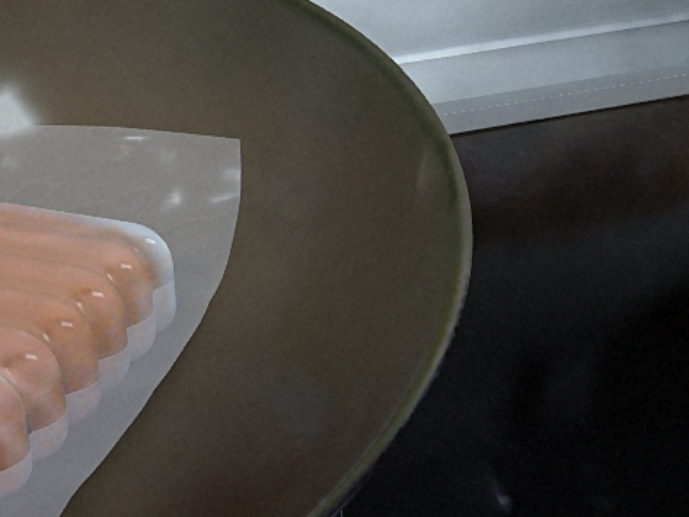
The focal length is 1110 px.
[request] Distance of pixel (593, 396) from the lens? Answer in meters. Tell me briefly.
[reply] Along the camera's viewing axis, pixel (593, 396) is 0.486 meters out.
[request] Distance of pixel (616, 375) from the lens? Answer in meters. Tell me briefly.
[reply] Along the camera's viewing axis, pixel (616, 375) is 0.497 meters out.
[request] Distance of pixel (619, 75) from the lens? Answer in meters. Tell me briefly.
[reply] Along the camera's viewing axis, pixel (619, 75) is 0.704 meters out.
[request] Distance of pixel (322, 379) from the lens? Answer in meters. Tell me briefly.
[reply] Along the camera's viewing axis, pixel (322, 379) is 0.350 meters out.
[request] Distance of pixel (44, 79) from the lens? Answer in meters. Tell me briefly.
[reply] Along the camera's viewing axis, pixel (44, 79) is 0.459 meters out.
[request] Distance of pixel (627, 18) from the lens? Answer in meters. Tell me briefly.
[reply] Along the camera's viewing axis, pixel (627, 18) is 0.752 meters out.
